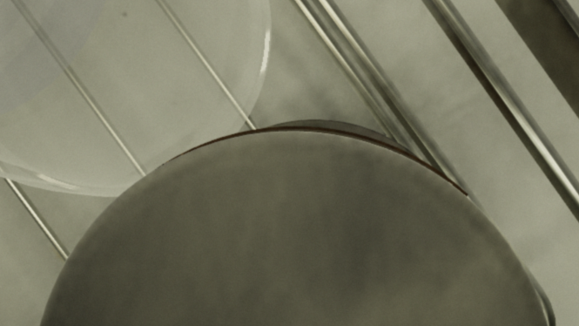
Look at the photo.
What distance is the spot at 378,21 from the camera at? Measure in cm. Roughly is fine.

~18 centimeters

I'd like the distance from the camera to the spot at 171,231. Measure in cm. Roughly is fine.

~7 centimeters

Is the camera closer to the spot at 245,139 than to the spot at 376,116?

Yes

I want to know how far the spot at 313,261 is from the camera. Measure in cm. Roughly is fine.

~7 centimeters

What's the straight distance from the spot at 560,126 over to the spot at 313,261? Measure in cm. Roughly is fine.

~13 centimeters

So how far away from us is the spot at 319,22 in this picture? Measure in cm. Roughly is fine.

~15 centimeters

Measure how far the spot at 378,21 and the spot at 245,139 are from each other. Measure in cm. Roughly is fine.

~11 centimeters

